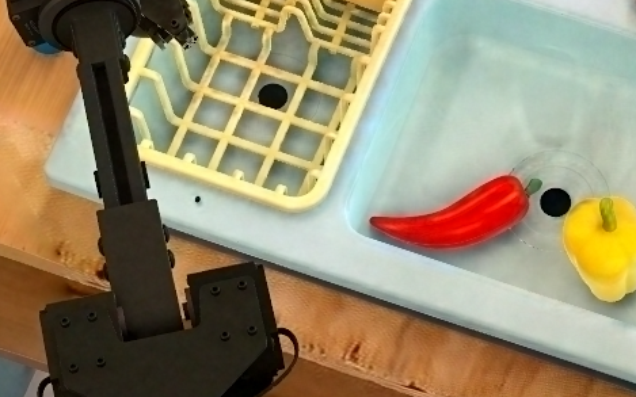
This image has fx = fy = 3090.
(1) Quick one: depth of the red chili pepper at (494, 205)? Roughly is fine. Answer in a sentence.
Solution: It's about 6 feet away.
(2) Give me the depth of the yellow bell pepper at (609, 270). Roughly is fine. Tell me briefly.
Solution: Approximately 5 feet.
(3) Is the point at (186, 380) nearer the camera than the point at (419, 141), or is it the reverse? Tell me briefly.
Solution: The point at (186, 380), it seems.
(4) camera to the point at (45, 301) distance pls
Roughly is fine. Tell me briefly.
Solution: 6 feet.
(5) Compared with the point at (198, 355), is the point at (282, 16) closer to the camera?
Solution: no
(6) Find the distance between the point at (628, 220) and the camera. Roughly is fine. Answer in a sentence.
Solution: I'd estimate 5 feet.
